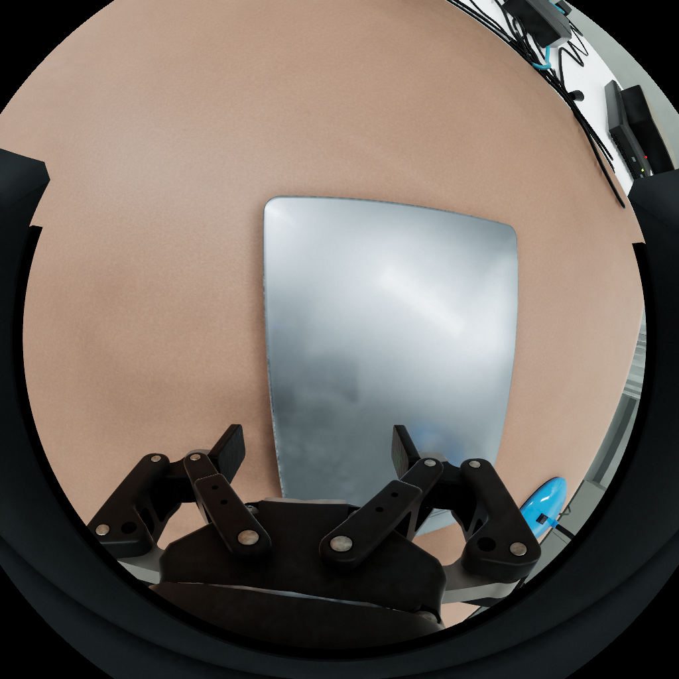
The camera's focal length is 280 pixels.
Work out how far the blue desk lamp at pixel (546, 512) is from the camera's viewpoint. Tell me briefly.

Roughly 28.3 centimeters.

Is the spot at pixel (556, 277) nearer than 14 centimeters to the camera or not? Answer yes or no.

No.

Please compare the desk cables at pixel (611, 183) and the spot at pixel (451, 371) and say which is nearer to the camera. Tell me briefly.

The spot at pixel (451, 371) is in front.

